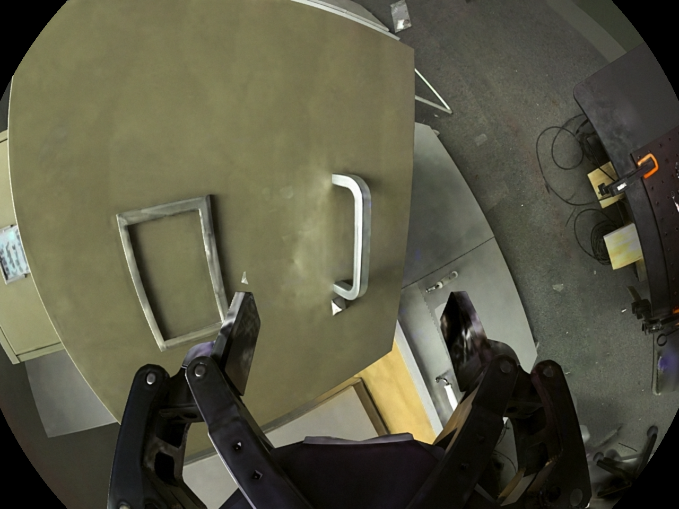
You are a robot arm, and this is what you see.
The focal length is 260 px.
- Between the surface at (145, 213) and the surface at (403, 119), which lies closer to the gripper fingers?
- the surface at (145, 213)
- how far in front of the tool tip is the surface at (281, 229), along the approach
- 5.1 centimetres
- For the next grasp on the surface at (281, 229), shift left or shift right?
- left
